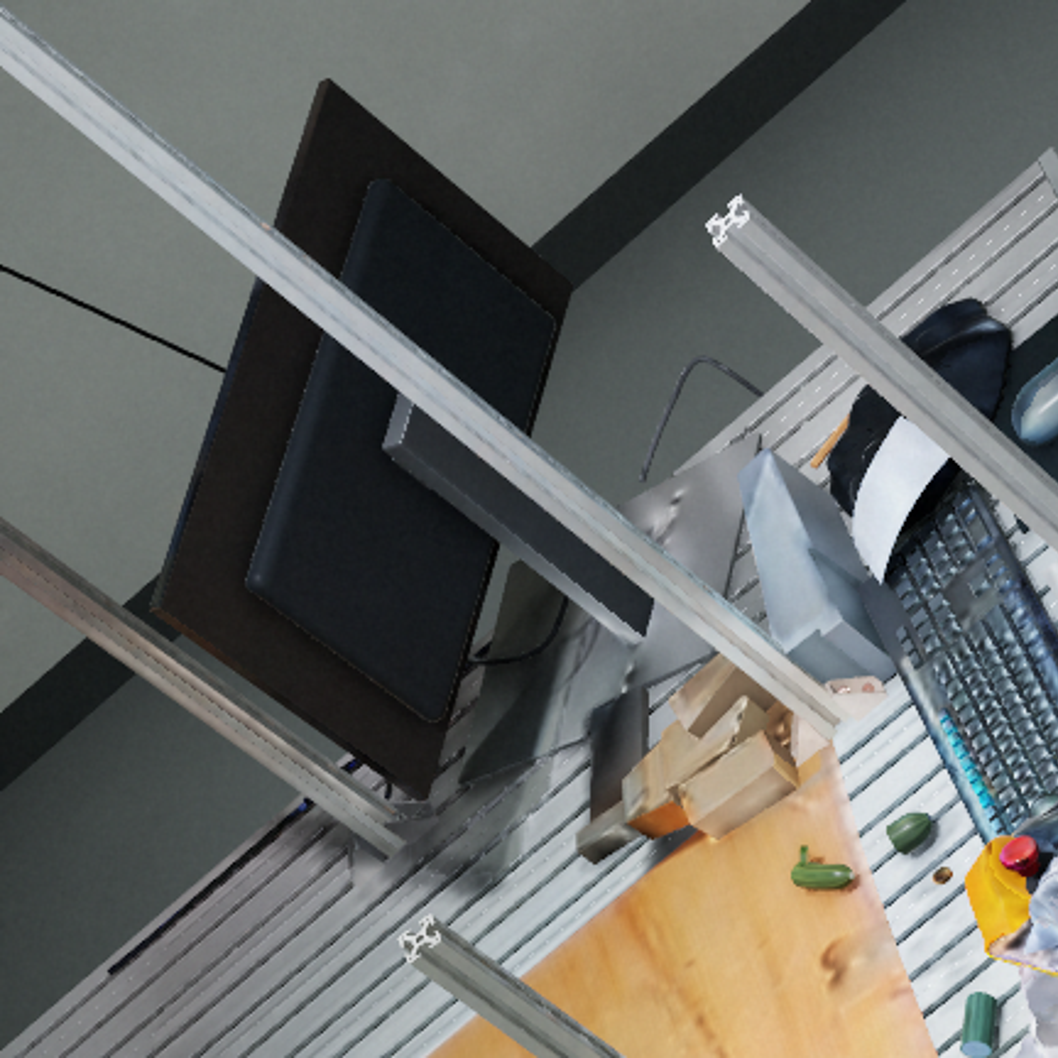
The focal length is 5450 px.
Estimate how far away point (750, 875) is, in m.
4.467
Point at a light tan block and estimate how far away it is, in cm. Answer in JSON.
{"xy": [679, 743], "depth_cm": 456.3}
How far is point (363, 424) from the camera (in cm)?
457.5
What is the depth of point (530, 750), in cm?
476.0
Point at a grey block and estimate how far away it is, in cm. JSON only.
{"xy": [787, 508], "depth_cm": 458.3}
